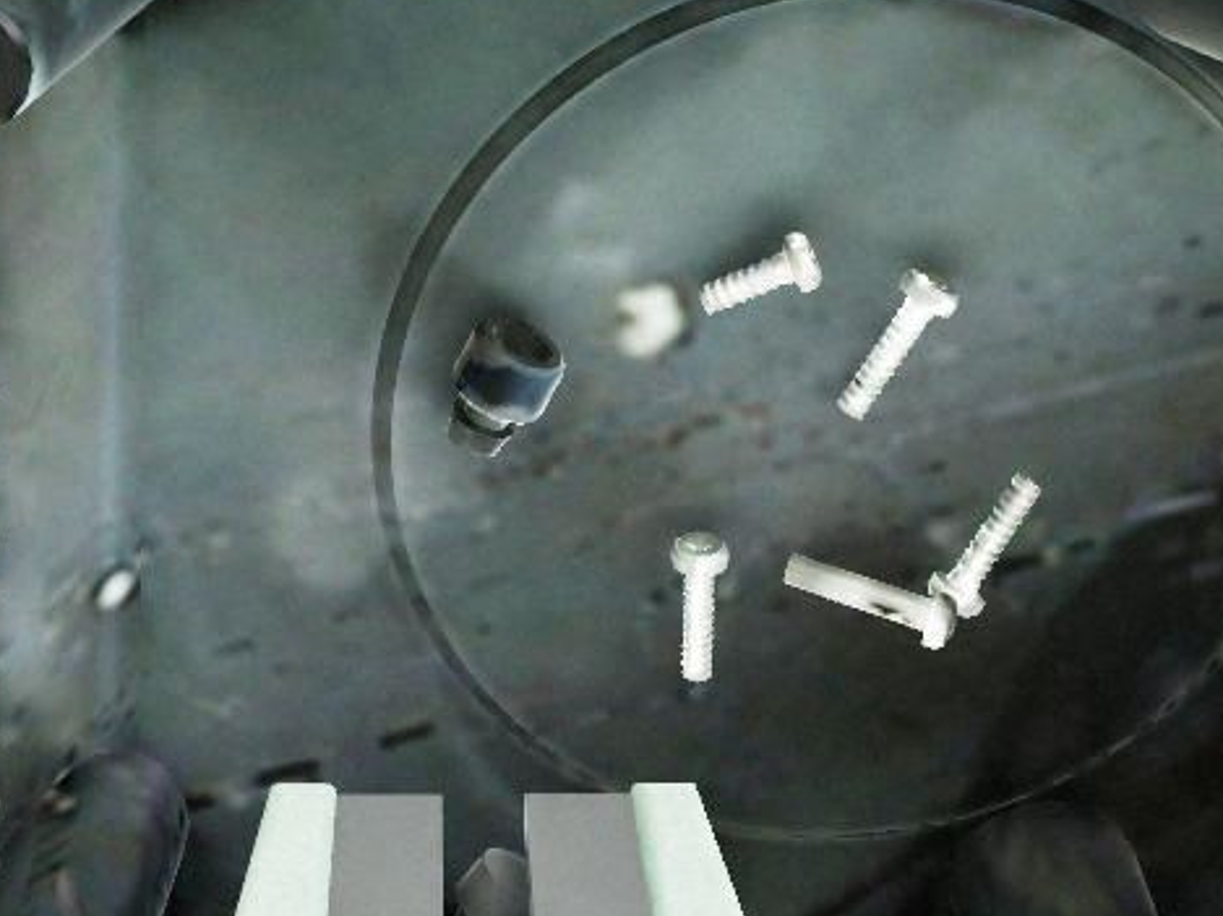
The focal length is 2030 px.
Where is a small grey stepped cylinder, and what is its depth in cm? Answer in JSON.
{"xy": [504, 377], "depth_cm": 17.6}
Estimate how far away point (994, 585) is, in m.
0.192
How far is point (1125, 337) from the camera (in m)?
0.184
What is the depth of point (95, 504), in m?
0.188
